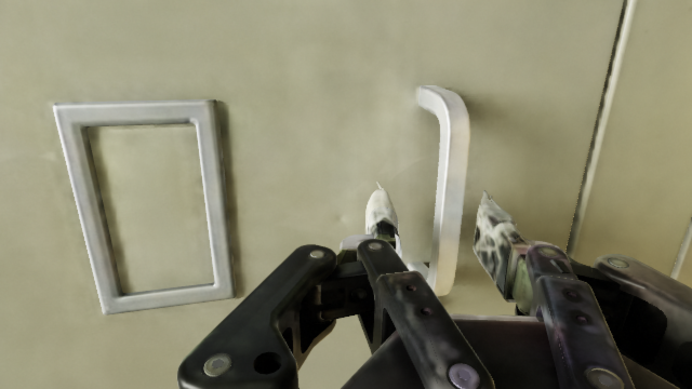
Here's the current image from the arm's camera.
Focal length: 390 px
Which is the more faraway one, the spot at (282,347) or the spot at (528,45)? Answer in a sentence.
Answer: Of the two, the spot at (282,347) and the spot at (528,45), the farther is the spot at (528,45).
Estimate depth: the spot at (500,19). Answer in a sentence.
Answer: From the lens, the spot at (500,19) is about 168 mm away.
Tell me the distance between the spot at (54,379) and the spot at (238,215). Answer in a sentence.
Answer: Between the spot at (54,379) and the spot at (238,215), the distance is 112 mm.
What is the distance between the camera and the spot at (238,215)? Answer in a sentence.
Answer: Along the camera's viewing axis, the spot at (238,215) is 170 mm out.
Say the depth of the spot at (340,36). Tell me briefly.
Answer: The camera depth at the spot at (340,36) is 154 mm.
